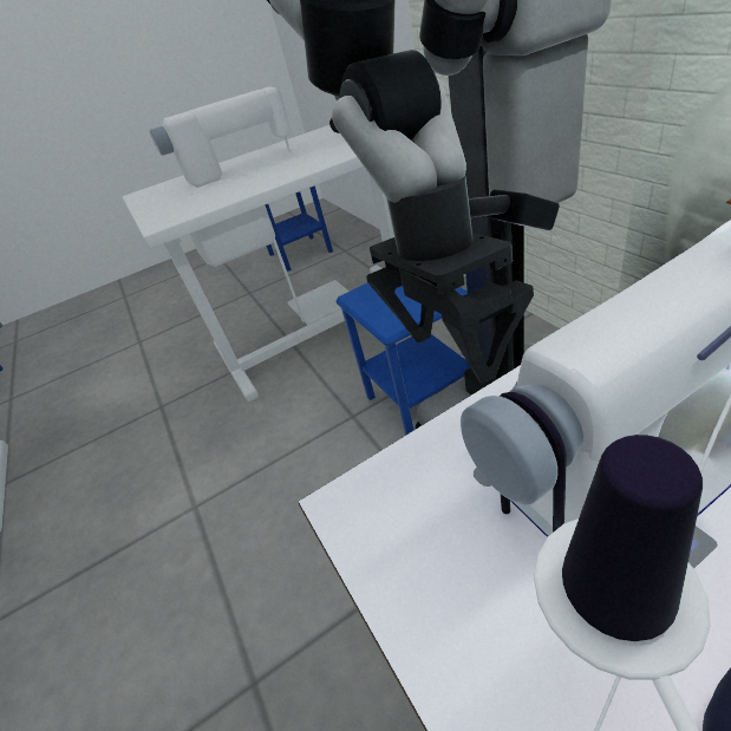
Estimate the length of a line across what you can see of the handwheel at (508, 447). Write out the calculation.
Actual span ≈ 8.7 cm
Opposite edges: (475, 402), (544, 494)
Span in the image = √((544 - 475)² + (494 - 402)²) = 115 px
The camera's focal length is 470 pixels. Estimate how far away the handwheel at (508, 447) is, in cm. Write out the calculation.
Distance from the camera = focal length × actual span / span in the image = 470 × 8.7 / 115 = 35.6 cm
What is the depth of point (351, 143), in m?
0.317
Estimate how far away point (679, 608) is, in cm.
25.3
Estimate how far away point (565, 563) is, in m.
0.267
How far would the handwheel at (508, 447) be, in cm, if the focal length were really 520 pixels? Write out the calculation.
Distance from the camera = focal length × actual span / span in the image = 520 × 8.7 / 115 = 39.3 cm
